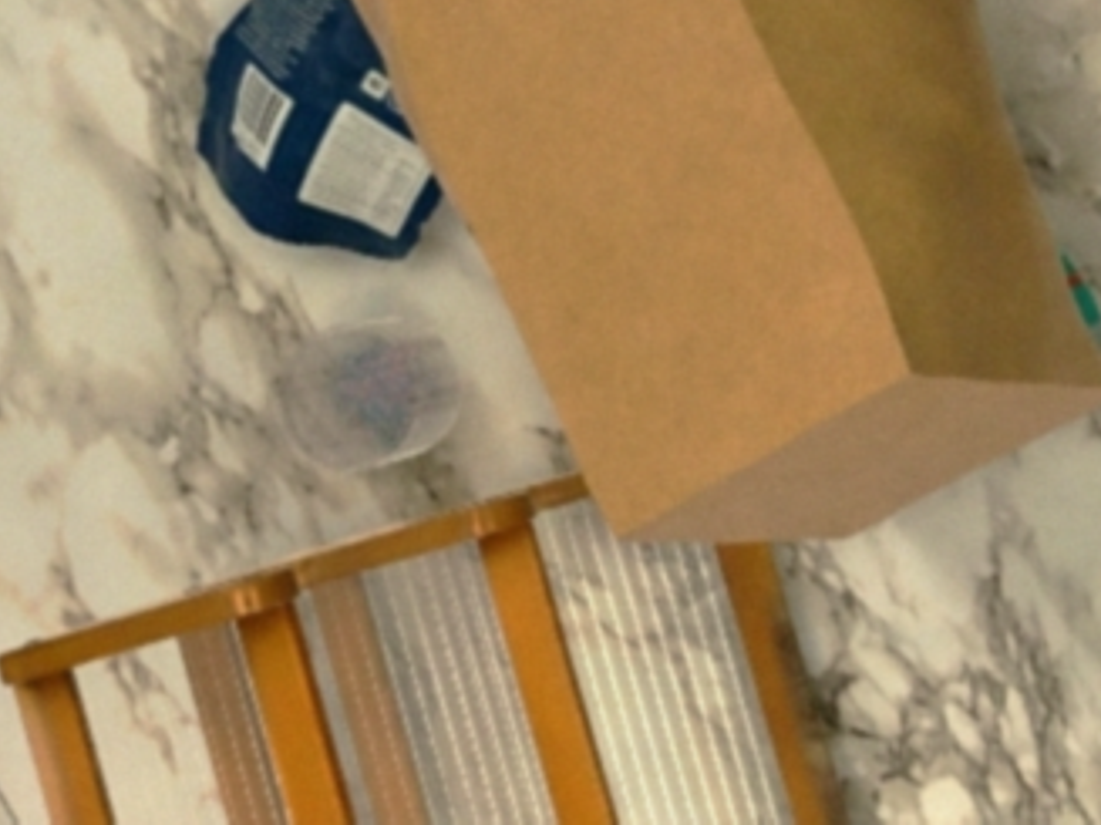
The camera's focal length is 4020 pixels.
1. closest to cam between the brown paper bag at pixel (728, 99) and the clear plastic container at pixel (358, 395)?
The brown paper bag
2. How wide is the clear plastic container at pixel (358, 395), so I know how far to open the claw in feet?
Around 0.2 ft
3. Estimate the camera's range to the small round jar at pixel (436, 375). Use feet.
Around 5.3 ft
